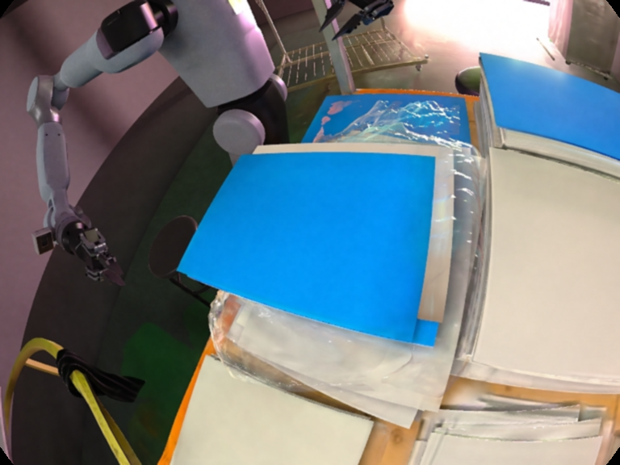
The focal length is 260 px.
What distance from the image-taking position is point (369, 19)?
28.5 cm

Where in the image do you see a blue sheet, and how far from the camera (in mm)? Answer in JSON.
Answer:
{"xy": [324, 232], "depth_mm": 326}

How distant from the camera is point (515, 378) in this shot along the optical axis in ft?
0.619

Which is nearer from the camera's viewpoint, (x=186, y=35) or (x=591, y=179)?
(x=591, y=179)

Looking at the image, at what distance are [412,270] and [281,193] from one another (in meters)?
0.222

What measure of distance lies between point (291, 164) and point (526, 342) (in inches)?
15.68

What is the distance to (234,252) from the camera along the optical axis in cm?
35.8

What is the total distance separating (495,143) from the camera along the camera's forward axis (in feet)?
0.925

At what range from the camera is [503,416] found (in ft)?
0.613

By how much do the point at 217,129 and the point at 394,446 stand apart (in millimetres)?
726

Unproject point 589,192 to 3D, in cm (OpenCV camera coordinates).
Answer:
(33.7, -4.8, 17.8)

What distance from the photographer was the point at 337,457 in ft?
0.719

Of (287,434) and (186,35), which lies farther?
(186,35)

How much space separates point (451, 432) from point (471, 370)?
78mm

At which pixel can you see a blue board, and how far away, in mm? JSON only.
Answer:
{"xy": [550, 100], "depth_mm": 232}

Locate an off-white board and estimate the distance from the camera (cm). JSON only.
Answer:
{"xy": [398, 147], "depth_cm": 36.4}

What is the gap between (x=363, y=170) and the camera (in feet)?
1.179

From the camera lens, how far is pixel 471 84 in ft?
2.117

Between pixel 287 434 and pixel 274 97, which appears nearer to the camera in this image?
pixel 287 434

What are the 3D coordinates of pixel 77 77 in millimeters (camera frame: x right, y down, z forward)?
(-487, -325, 314)
